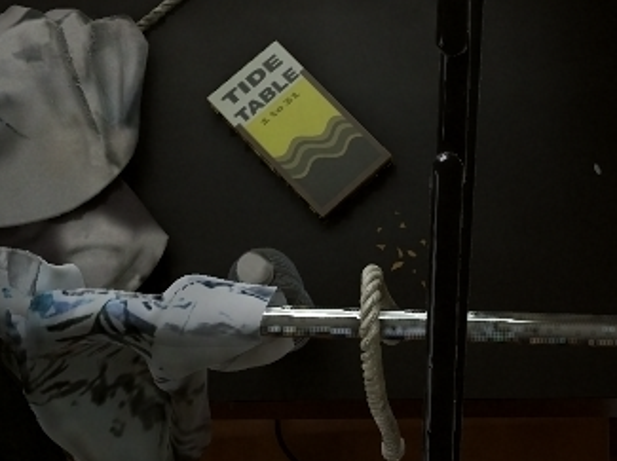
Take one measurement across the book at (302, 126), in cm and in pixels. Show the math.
Real size ≈ 9.4 cm
Opposite edges: (266, 162), (333, 96)
Size in the image = √((333 - 266)² + (162 - 96)²) = 94 px
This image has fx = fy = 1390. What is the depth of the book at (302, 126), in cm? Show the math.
Depth = focal length · real size / size in the image = 1390 · 9.4 / 94 = 139.0 cm
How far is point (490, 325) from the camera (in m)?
0.904
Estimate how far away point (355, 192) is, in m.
1.380
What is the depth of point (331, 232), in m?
1.368
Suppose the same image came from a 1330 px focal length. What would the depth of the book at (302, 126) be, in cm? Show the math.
Depth = focal length · real size / size in the image = 1330 · 9.4 / 94 = 133.0 cm
